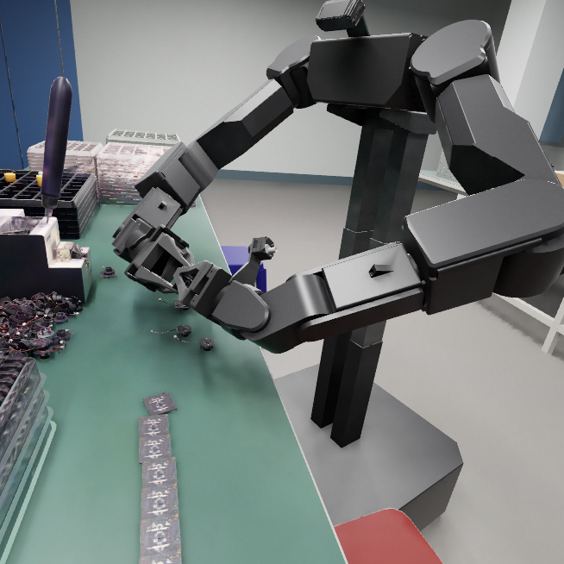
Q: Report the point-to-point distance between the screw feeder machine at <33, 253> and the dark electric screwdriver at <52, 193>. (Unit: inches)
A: 4.8 in
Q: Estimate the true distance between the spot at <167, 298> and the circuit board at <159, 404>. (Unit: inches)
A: 13.9 in
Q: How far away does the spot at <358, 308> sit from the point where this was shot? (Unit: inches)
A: 18.3 in
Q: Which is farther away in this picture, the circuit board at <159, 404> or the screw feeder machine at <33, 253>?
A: The screw feeder machine
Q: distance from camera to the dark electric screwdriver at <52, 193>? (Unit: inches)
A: 30.8 in
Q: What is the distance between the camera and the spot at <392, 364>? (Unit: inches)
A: 83.4 in
